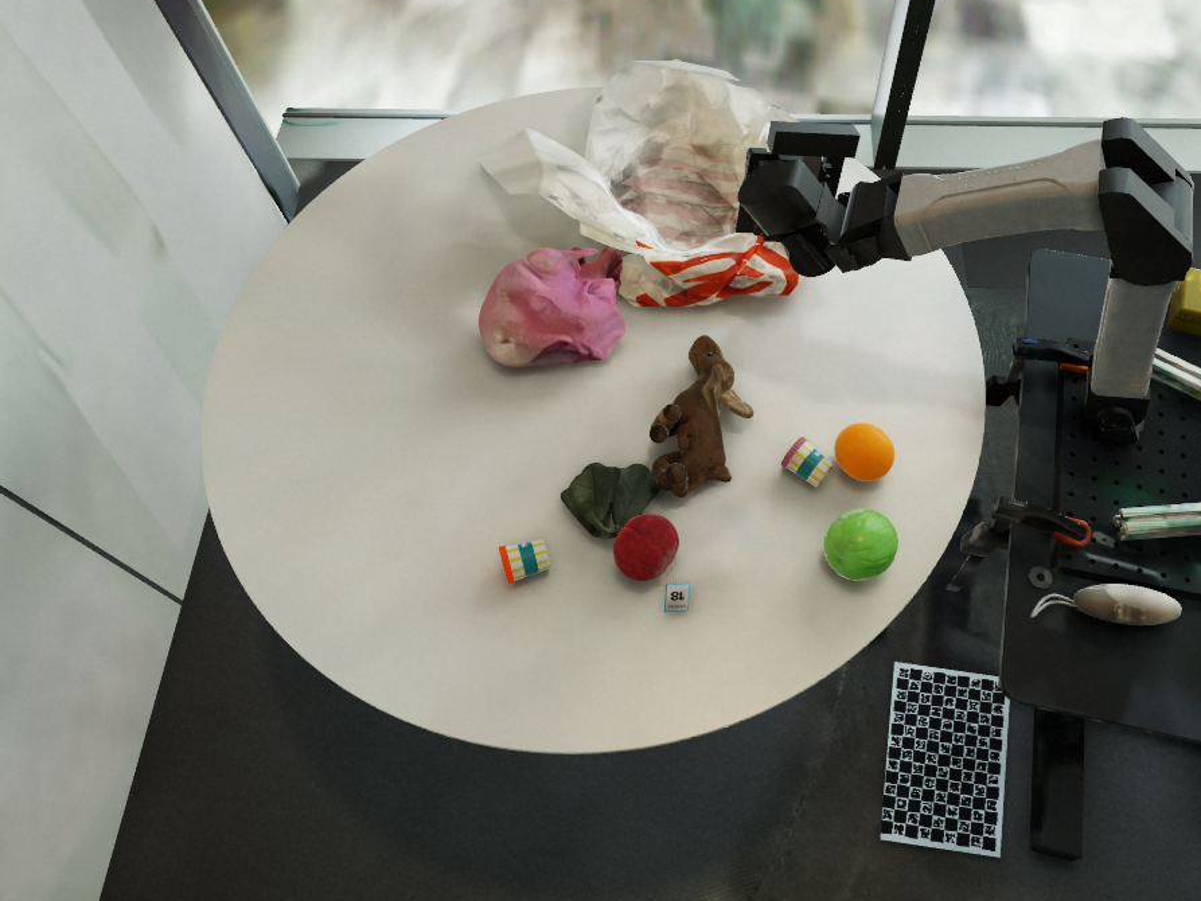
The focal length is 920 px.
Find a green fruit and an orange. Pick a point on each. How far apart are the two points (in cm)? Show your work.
Green fruit: at (858, 546), depth ~ 99.0 cm
Orange: at (853, 452), depth ~ 106.0 cm
Gap across the image ~ 10.0 cm
Depth gap = 106.0 - 99.0 = 7.0 cm
Distance = sqrt(gap across the image**2 + depth gap**2) = sqrt(10.0**2 + 7.0**2) = 12.2 cm
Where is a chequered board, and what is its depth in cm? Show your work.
Pixel: (942, 772)
Opposite edges: (939, 848), (954, 671)
Span in the image = sqrt((954 - 939)**2 + (848 - 671)**2) = 178 px
Real span ~ 31.4 cm
Depth = focal length * real span / span in the image = 920 * 31.4 / 178 = 162.3 cm
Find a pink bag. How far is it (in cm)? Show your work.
Pixel: (546, 295)
Opposite edges: (480, 309), (617, 303)
Span in the image = sqrt((617 - 480)**2 + (309 - 303)**2) = 137 px
Real span ~ 17.9 cm
Depth = focal length * real span / span in the image = 920 * 17.9 / 137 = 120.2 cm
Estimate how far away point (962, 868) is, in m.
1.60
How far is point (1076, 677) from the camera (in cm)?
94.9
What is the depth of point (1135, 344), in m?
0.94
